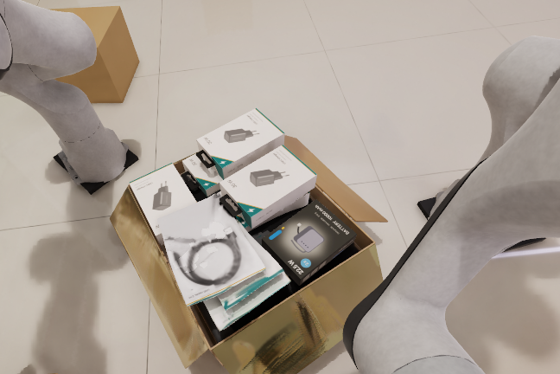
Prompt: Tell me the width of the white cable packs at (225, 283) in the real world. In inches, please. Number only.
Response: 5.7

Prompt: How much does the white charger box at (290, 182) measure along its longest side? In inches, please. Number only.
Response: 6.6

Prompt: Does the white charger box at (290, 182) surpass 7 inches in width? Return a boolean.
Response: false

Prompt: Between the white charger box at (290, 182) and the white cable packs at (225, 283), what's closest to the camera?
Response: white cable packs

